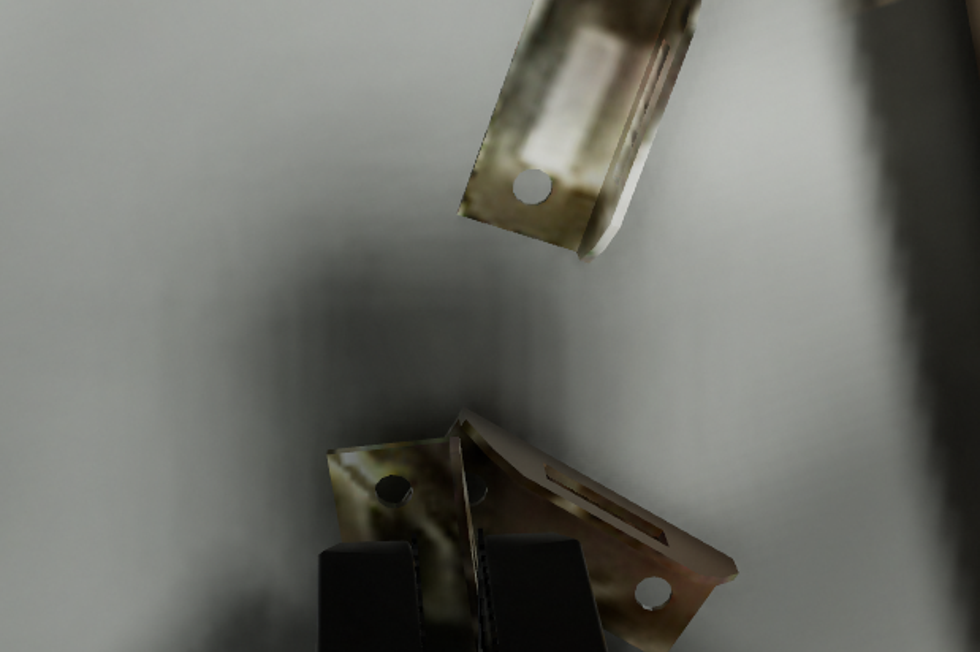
The in-plane displacement between the gripper axis and the metal bracket at (610, 98) amounts to 0.024 m to the right and 0.013 m up.
The horizontal and vertical correction to target pixel (730, 575) is 0.041 m to the right and 0.044 m down.
Relative to my fingers, pixel (543, 504) is on my right.
The lateral shift required before the jaws line up with pixel (575, 524) is 0.022 m to the right.
Projected onto the approach axis, the distance from the fingertips to the metal bracket at (610, 98) comes to 0.067 m.
Pixel (730, 575) lies ahead of the gripper tips, along the gripper axis, by 0.049 m.
Pixel (543, 504) is at a depth of 0.239 m.
